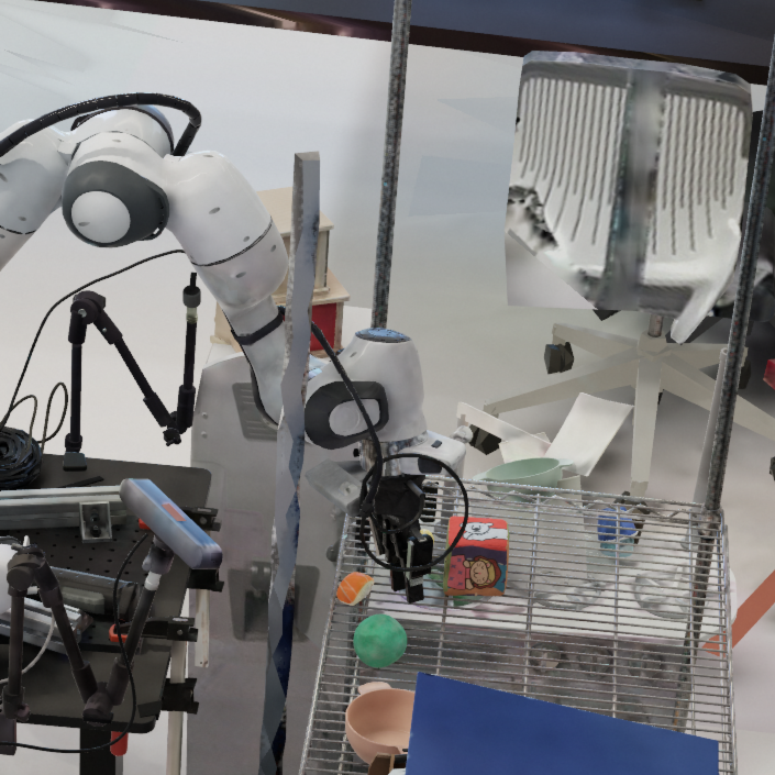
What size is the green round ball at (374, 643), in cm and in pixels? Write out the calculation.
Real span ≈ 6.8 cm
Endpoints: (358, 656), (401, 624)
Span in pixels = √((401 − 358)² + (656 − 624)²) = 54 px
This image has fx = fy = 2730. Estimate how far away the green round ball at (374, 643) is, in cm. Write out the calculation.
Distance from the camera = focal length × real span ÷ span in pixels = 2730 × 6.8 ÷ 54 = 343.8 cm
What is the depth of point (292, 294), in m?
2.280
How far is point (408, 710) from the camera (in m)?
3.404
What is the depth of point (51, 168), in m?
3.162
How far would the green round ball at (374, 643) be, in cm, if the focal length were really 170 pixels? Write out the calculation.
Distance from the camera = focal length × real span ÷ span in pixels = 170 × 6.8 ÷ 54 = 21.4 cm
